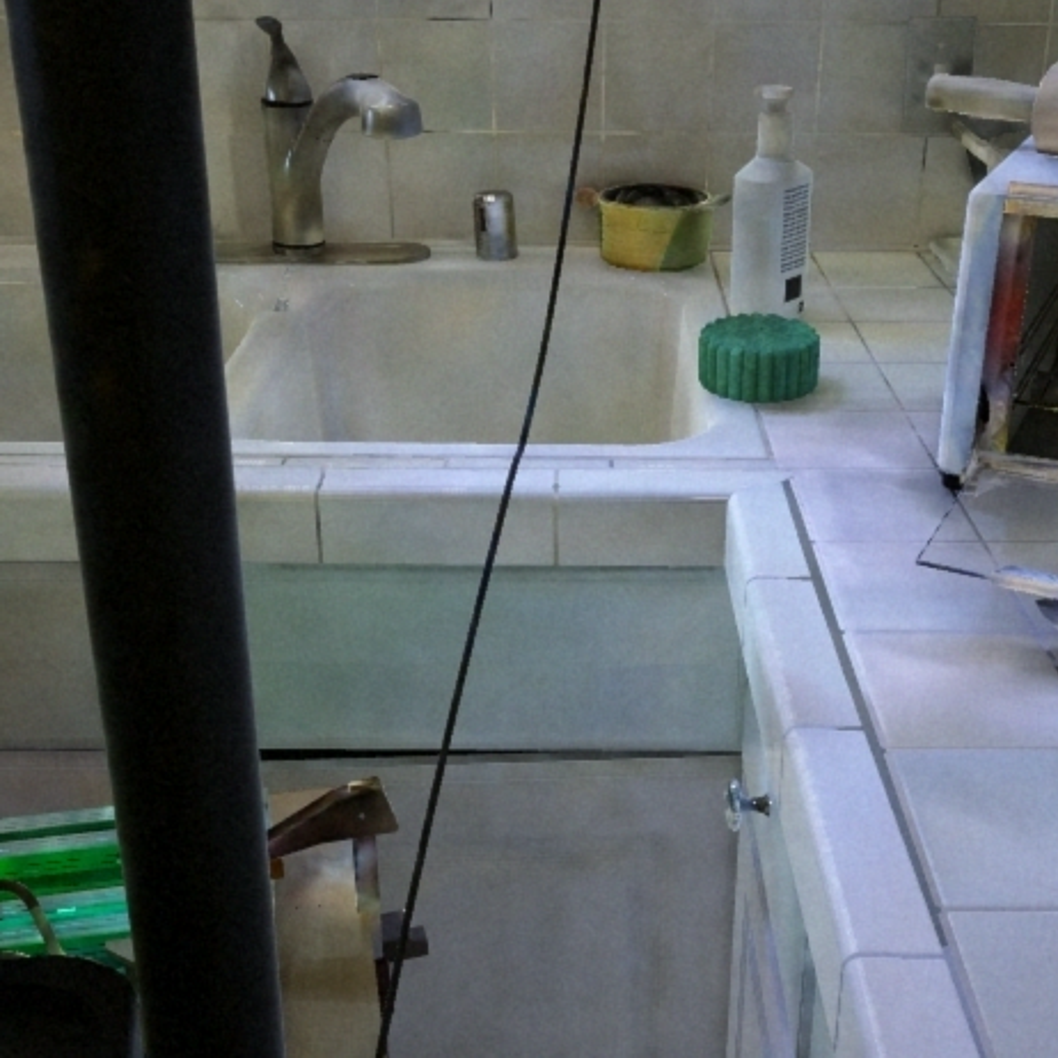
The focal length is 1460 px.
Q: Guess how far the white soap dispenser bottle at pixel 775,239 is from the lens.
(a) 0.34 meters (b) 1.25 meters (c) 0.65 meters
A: (b)
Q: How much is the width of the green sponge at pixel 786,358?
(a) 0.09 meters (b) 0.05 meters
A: (a)
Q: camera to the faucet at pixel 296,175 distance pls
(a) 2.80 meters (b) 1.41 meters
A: (b)
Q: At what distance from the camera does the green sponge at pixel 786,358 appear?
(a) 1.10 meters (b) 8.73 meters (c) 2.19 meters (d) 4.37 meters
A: (a)
